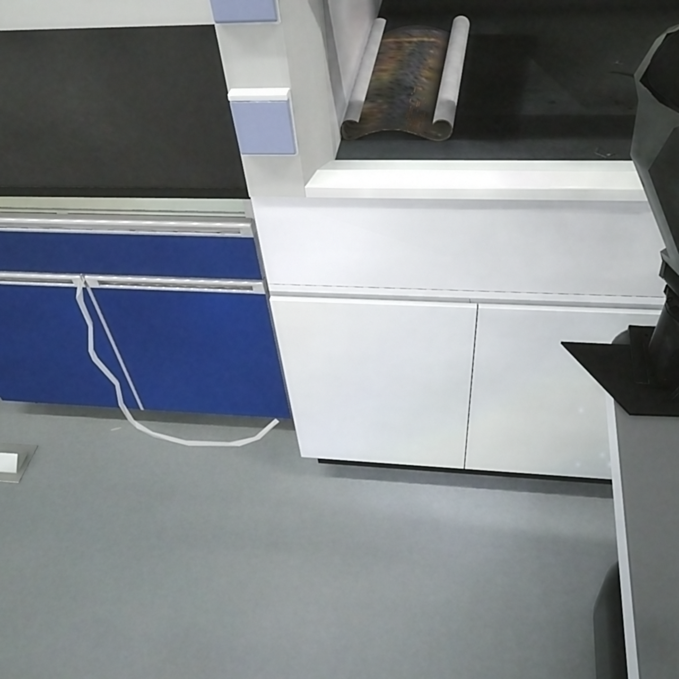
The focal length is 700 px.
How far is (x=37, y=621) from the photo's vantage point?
1524 mm

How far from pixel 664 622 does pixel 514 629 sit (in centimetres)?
81.6

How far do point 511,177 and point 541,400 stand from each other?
0.503 m

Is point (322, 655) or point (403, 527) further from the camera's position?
point (403, 527)

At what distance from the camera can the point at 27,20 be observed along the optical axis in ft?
6.103

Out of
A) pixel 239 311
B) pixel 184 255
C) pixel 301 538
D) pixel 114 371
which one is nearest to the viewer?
pixel 184 255

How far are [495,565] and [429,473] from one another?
0.273 meters

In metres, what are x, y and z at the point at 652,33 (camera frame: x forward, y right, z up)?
(1.371, 0.612, 0.598)

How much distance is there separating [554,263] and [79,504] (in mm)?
1262

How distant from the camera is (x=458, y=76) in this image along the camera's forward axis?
1244mm

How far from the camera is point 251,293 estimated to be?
1471 millimetres

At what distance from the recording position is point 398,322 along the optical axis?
1281 mm

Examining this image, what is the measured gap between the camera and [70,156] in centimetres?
138.3

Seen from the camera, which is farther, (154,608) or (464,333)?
(154,608)

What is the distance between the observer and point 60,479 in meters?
1.782

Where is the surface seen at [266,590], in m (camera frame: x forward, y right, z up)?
(1.532, -0.159, -0.548)

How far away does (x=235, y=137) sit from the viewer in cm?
138.5
